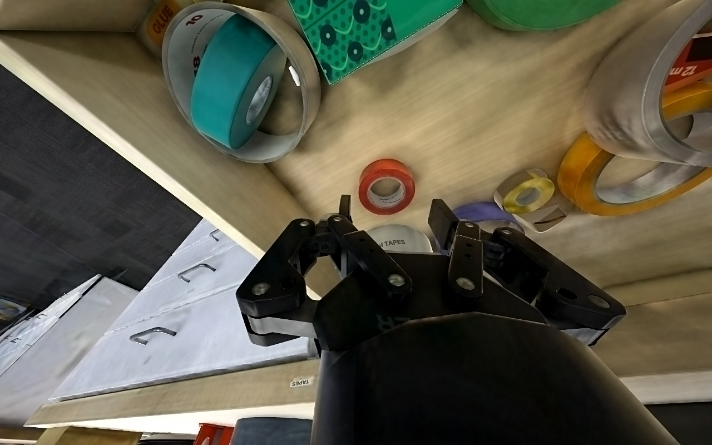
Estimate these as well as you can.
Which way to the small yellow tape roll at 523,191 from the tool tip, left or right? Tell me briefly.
right
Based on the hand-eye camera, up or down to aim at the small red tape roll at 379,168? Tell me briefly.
Up, in its own frame.
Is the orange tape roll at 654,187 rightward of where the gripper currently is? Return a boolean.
True
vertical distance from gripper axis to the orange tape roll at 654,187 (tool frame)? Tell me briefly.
Shift 0.6 centimetres up to line up.
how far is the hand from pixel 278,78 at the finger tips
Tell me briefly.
12.4 centimetres from the fingertips.
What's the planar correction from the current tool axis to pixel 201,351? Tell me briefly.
26.2 centimetres to the left and 25.7 centimetres down.
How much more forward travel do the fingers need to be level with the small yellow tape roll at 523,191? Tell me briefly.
About 4.7 centimetres, forward only.
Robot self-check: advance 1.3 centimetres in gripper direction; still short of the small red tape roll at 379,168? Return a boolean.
True
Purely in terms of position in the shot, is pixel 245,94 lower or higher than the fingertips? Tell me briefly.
In the shot, pixel 245,94 appears higher than the fingertips.
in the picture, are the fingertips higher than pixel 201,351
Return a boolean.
True.
